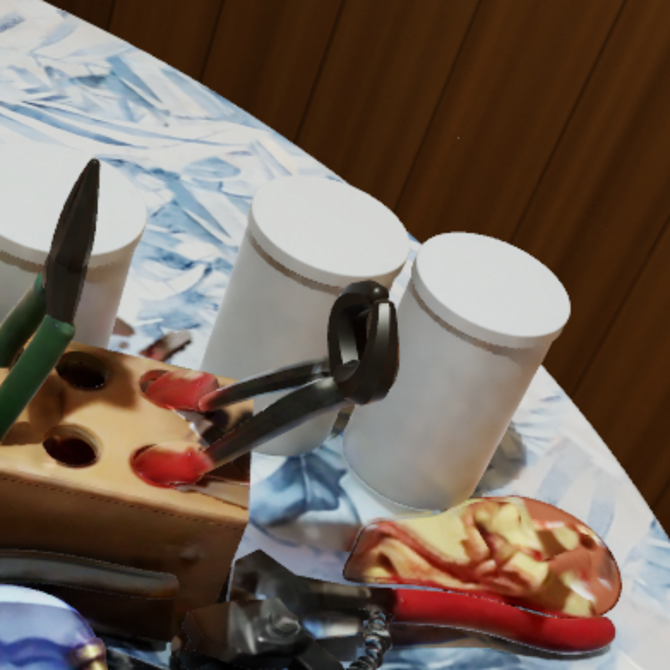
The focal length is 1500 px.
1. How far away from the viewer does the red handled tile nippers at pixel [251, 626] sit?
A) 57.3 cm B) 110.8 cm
A)
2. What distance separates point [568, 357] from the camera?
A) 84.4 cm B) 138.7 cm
B)
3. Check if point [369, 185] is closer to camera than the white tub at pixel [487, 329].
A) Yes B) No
B)
